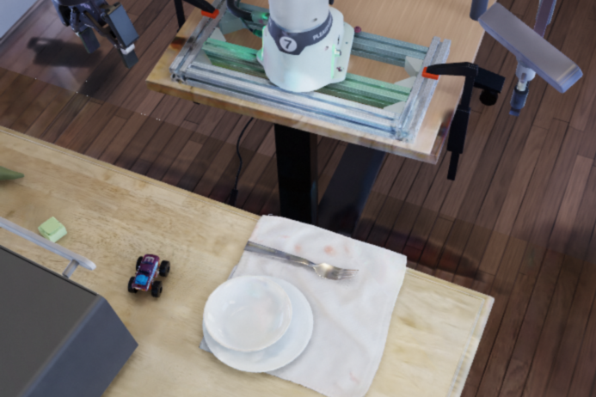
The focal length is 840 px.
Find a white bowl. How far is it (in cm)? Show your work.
Position in the image: (253, 313)
Edge pixels: (204, 314), (292, 314)
Size in pixels = 292 − 204 = 88 px
Actual size ≈ 13.6 cm
Distance = focal length × actual size / size in pixels = 840 × 13.6 / 88 = 129.8 cm
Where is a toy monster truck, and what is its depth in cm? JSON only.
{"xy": [137, 283], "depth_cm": 133.1}
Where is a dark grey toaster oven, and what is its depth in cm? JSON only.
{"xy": [74, 364], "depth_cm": 112.5}
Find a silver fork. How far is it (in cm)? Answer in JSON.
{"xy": [322, 270], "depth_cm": 139.0}
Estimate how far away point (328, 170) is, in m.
2.70
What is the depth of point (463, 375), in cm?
129.4
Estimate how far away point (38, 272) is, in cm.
114.7
